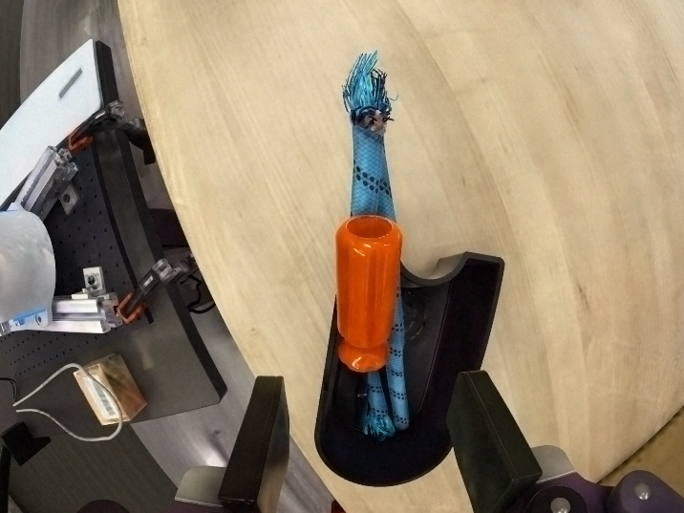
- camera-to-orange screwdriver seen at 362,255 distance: 0.129 meters
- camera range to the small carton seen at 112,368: 0.358 meters
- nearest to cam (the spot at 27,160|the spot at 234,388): The spot at 27,160
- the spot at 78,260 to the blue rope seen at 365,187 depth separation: 0.218 meters
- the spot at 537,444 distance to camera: 0.255 meters
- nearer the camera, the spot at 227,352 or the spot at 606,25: The spot at 606,25
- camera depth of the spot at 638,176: 0.224 meters
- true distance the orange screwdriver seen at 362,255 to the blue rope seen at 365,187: 0.033 meters
